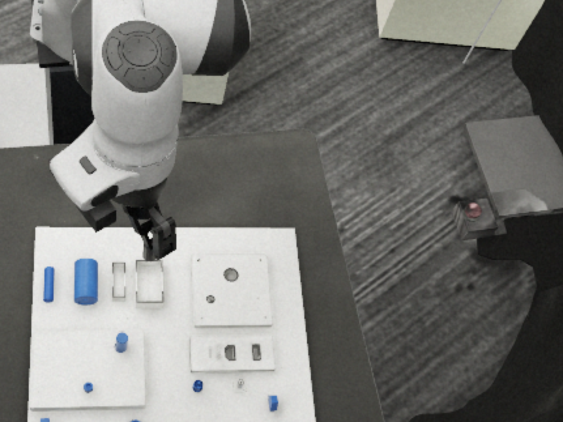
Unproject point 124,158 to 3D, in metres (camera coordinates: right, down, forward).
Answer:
(-0.156, -0.052, 0.944)

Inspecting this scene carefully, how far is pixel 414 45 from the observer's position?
2.65 metres

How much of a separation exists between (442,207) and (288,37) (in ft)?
2.05

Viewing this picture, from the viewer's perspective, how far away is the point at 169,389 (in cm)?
128.9

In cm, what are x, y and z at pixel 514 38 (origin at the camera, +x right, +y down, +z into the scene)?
(63.2, -47.0, 263.6)

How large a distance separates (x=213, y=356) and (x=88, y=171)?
1.444 feet

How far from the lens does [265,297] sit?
1.37 metres

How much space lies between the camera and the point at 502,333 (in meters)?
2.27

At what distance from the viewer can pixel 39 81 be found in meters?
2.12

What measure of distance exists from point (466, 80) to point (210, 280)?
1469mm

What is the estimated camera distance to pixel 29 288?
133.0 centimetres

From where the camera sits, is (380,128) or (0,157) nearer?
(0,157)

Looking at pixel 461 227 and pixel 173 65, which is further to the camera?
pixel 461 227

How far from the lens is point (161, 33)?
2.876 ft

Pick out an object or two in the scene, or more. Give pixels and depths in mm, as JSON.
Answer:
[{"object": "white task board", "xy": [227, 302], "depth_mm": 1357}, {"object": "large blue cylinder", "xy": [82, 293], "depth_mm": 1299}, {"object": "stop button box", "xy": [466, 213], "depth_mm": 2333}, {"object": "grey panel", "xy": [516, 157], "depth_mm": 2507}]

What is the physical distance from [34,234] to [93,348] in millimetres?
203

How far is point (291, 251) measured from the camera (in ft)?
4.67
